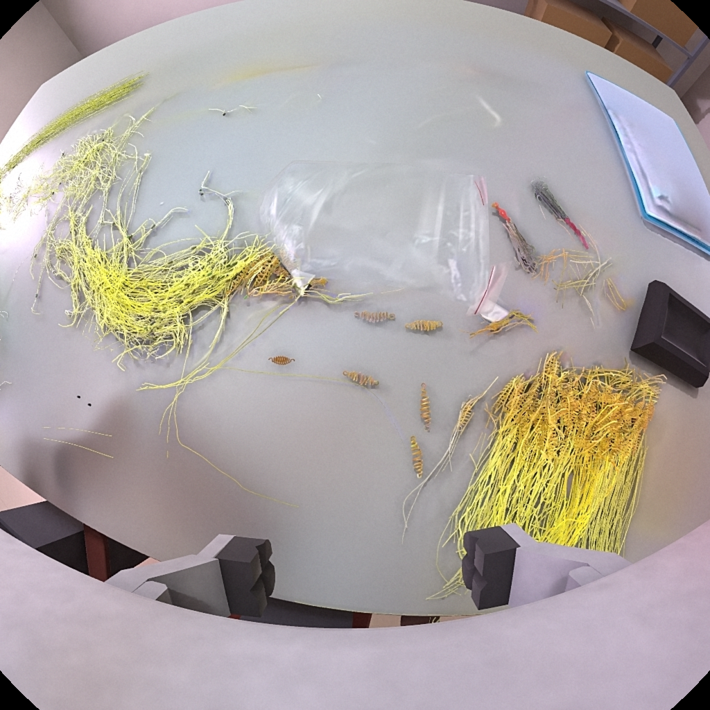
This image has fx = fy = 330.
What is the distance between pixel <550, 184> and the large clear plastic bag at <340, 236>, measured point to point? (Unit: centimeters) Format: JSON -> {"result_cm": 25.0}
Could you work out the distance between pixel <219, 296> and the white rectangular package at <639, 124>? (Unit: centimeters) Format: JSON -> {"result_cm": 62.9}
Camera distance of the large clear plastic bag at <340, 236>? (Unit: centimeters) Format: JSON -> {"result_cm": 25.4}
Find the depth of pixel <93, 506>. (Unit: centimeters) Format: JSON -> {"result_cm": 25.4}
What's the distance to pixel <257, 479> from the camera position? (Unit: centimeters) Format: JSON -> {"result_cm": 25.5}
